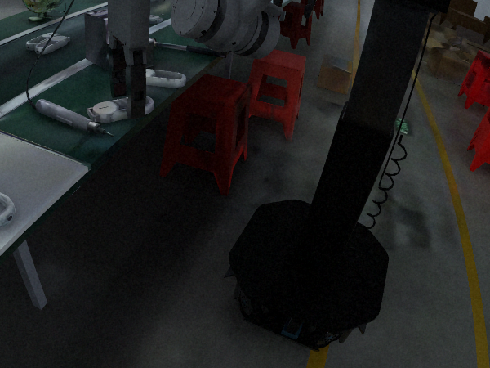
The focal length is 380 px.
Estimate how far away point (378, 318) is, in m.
1.326
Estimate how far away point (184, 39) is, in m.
1.371
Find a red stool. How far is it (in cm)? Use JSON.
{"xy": [207, 110], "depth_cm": 165.8}
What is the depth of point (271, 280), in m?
1.129
